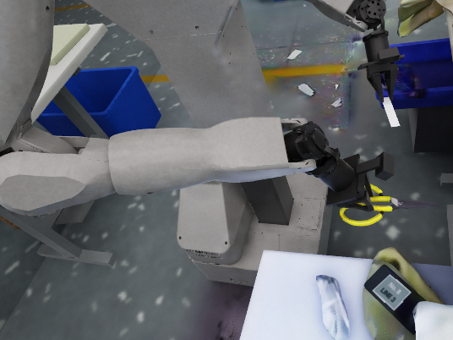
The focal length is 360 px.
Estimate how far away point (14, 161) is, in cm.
50.1
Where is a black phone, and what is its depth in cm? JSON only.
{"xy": [406, 300], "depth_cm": 83.2}
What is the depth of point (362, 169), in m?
0.655
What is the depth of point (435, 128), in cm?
156.8
